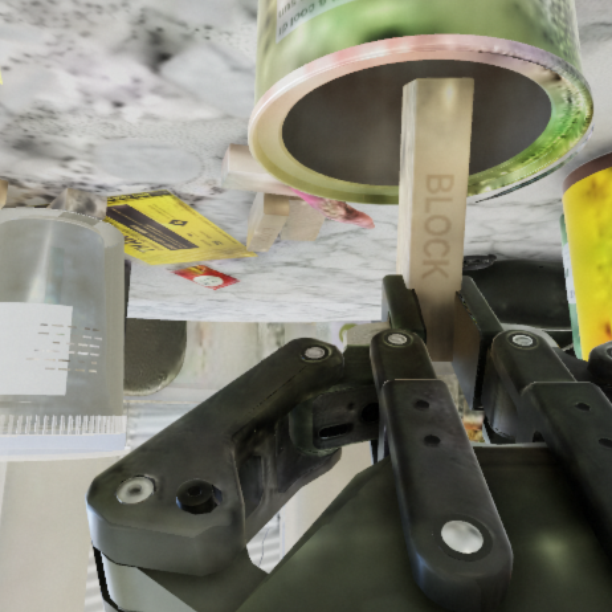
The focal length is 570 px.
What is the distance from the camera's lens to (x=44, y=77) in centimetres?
22.2

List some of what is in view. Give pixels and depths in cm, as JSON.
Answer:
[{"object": "wooden block", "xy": [423, 111], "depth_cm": 14.0}, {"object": "clear plastic tub", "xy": [29, 350], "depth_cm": 30.4}]

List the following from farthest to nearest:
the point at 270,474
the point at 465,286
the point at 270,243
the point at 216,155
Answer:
1. the point at 270,243
2. the point at 216,155
3. the point at 465,286
4. the point at 270,474

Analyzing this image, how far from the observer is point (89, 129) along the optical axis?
10.39 inches

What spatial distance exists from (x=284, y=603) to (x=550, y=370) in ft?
0.228

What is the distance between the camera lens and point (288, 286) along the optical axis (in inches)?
23.73

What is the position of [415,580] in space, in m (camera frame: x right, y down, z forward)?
(0.013, 0.033, 0.072)

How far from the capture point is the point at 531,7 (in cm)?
11.6

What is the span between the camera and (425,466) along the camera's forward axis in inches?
3.25

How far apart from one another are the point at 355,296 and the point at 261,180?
0.375 m

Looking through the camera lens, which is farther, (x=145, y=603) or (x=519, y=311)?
(x=519, y=311)

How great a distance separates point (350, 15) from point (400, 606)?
0.348 ft

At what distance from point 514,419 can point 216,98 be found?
0.179 metres

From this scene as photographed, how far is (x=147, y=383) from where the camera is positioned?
1851 mm

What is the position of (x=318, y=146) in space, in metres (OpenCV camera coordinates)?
(0.004, -0.054, 0.186)

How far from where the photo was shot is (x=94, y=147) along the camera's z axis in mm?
283

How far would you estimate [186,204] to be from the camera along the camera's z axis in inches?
14.08

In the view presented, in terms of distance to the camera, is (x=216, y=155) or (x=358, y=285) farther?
(x=358, y=285)
